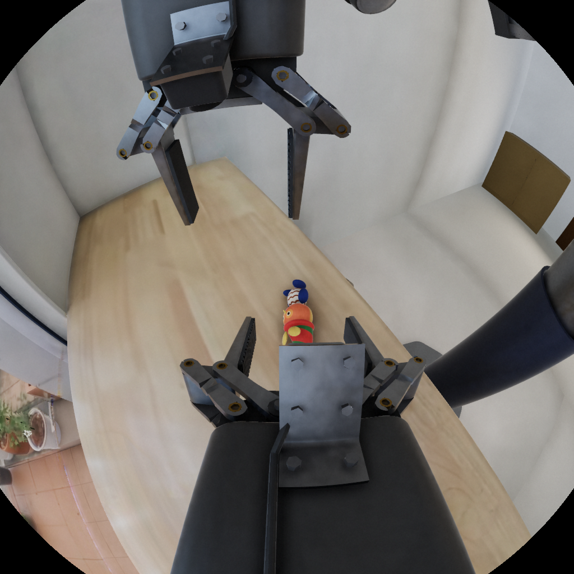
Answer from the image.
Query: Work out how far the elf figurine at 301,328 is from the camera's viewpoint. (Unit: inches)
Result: Roughly 9.2 inches
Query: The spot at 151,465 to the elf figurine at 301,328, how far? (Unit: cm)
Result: Roughly 21.6 centimetres
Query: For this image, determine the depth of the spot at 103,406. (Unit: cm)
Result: Roughly 20.0 centimetres
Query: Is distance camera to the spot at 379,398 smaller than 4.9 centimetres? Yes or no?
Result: No
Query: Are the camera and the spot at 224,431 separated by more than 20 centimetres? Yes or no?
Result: No
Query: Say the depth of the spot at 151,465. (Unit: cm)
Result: Roughly 17.0 centimetres
